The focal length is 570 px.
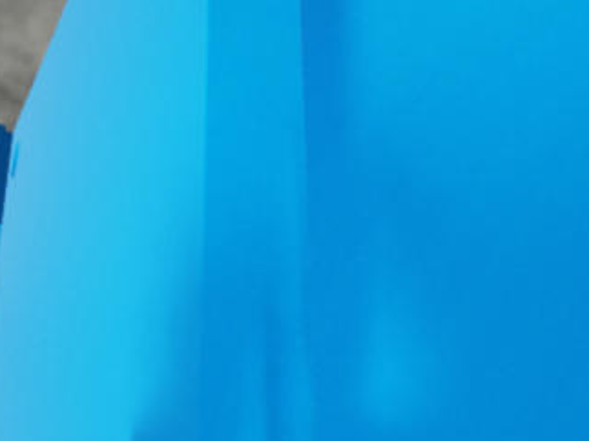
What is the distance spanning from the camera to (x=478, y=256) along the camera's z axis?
0.166 metres

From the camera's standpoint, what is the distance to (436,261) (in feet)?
0.583

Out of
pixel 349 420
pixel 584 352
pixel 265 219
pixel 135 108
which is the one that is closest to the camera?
pixel 584 352

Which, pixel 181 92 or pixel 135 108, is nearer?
pixel 181 92

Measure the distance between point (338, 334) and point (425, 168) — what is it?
0.212ft

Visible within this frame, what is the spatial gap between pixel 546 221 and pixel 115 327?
0.147 metres

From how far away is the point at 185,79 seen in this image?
0.606 feet

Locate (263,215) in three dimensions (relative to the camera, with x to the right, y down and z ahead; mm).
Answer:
(-9, -1, 169)

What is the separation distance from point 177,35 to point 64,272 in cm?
15.7

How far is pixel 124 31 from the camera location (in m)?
0.259

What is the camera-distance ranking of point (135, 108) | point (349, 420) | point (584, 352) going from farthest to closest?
point (135, 108)
point (349, 420)
point (584, 352)

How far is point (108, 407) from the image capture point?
201mm

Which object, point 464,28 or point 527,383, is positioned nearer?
point 527,383

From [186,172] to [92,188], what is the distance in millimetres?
118

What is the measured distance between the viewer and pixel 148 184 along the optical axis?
0.655ft

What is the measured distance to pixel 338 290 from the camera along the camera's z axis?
20.9cm

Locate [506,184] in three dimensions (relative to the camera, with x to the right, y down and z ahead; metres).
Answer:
(0.058, -0.010, 0.165)

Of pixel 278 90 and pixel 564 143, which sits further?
pixel 278 90

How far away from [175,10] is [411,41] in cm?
8.5

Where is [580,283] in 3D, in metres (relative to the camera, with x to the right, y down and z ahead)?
(0.067, 0.015, 0.142)

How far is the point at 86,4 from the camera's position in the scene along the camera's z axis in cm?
35.0

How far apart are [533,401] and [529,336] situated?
0.016m

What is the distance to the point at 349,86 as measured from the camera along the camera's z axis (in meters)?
0.235
